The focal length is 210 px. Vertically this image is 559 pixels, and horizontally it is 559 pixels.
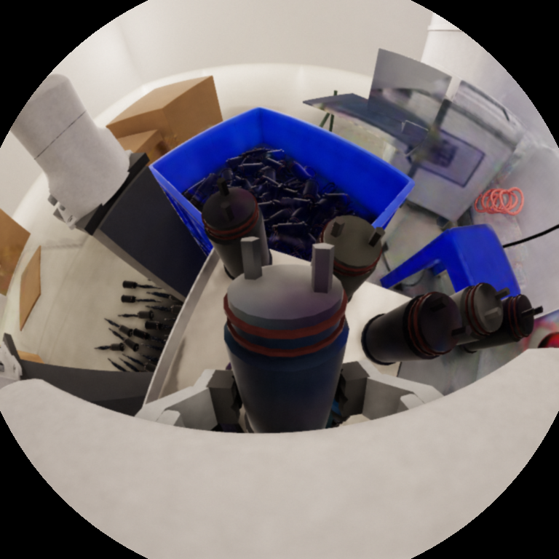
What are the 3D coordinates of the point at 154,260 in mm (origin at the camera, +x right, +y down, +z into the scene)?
(-268, -41, 401)

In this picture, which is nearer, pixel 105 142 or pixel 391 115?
pixel 105 142

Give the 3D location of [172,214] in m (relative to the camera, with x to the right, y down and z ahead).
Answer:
(-0.233, -0.142, 0.409)

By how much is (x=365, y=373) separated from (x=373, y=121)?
3.463 feet

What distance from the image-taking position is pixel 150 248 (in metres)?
0.377

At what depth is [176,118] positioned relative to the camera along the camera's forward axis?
3.183 feet

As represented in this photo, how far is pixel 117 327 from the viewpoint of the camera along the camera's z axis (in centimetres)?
86.3

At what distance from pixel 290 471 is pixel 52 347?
1849 mm

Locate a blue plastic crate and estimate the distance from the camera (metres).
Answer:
(382,201), 0.529 metres

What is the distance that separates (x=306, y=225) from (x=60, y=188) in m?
0.524

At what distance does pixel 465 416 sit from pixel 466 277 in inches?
25.33

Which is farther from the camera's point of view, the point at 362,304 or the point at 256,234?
the point at 362,304

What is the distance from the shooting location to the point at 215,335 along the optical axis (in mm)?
181

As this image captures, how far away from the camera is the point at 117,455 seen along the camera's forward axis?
2.1 cm

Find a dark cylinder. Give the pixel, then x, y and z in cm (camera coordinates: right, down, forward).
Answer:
[286, 311], at (0.2, 0.7, 4.9)

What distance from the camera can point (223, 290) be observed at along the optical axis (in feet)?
0.645

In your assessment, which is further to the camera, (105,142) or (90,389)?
(90,389)

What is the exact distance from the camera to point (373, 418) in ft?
0.206

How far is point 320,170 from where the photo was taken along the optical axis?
0.625 m
